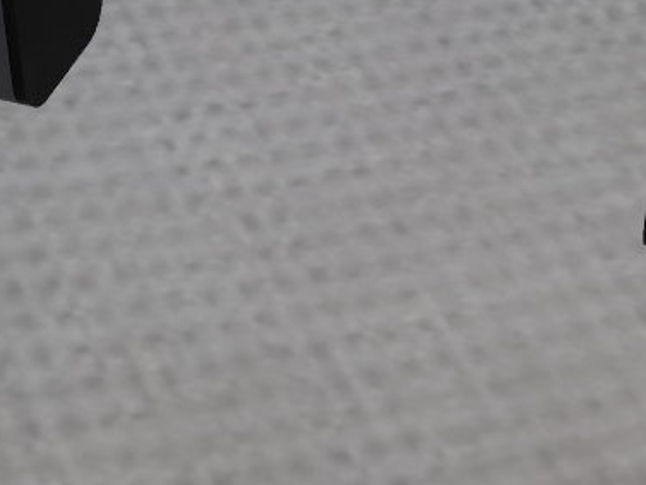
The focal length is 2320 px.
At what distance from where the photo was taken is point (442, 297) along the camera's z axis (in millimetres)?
499

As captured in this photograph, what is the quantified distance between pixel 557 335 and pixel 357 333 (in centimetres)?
4.2

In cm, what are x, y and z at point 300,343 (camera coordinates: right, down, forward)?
(-0.5, 2.1, 48.6)

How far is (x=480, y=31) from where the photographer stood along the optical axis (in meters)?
0.586

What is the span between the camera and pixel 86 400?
0.470 metres

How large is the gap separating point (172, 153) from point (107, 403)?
0.292 ft

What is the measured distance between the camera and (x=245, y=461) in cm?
45.6

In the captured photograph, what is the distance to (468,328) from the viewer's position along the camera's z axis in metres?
0.491

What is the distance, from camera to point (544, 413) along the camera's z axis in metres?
0.470

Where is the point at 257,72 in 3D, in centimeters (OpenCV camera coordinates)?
(-1.6, -4.1, 56.9)

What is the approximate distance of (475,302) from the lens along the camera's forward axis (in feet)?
1.635

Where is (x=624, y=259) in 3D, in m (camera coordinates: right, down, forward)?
(0.067, 0.004, 0.512)

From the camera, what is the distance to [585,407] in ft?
1.547

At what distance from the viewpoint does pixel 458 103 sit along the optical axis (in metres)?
0.560
